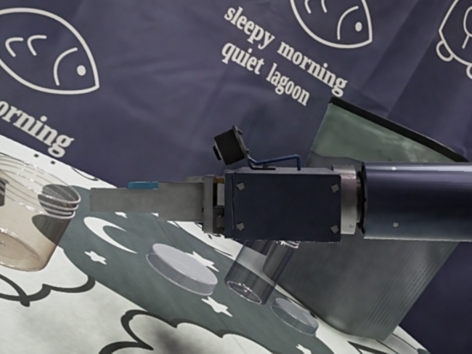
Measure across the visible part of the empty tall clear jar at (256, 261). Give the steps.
True size ≈ 5.8 cm
Edges: (239, 251), (281, 275)
Size in pixels = √((281 - 239)² + (275 - 251)²) = 48 px
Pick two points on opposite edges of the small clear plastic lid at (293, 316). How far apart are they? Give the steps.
True size ≈ 6.0 cm
Edges: (273, 303), (316, 330)
Size in pixels = √((316 - 273)² + (330 - 303)²) = 51 px
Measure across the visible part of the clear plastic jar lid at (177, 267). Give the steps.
True size ≈ 8.2 cm
Edges: (149, 251), (214, 288)
Size in pixels = √((214 - 149)² + (288 - 251)²) = 75 px
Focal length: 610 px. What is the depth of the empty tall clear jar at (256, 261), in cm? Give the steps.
Depth = focal length · true size / size in pixels = 610 · 5.8 / 48 = 73.7 cm
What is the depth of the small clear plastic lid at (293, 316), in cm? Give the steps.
Depth = focal length · true size / size in pixels = 610 · 6.0 / 51 = 71.8 cm
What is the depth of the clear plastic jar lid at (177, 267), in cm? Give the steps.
Depth = focal length · true size / size in pixels = 610 · 8.2 / 75 = 66.7 cm
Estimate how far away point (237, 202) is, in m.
0.39
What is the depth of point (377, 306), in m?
0.84
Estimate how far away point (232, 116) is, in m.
1.01
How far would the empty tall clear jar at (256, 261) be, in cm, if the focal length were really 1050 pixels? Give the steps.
Depth = focal length · true size / size in pixels = 1050 · 5.8 / 48 = 126.9 cm
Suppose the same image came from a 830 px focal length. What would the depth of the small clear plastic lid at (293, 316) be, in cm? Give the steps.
Depth = focal length · true size / size in pixels = 830 · 6.0 / 51 = 97.6 cm
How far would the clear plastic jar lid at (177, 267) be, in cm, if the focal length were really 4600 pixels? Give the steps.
Depth = focal length · true size / size in pixels = 4600 · 8.2 / 75 = 502.9 cm
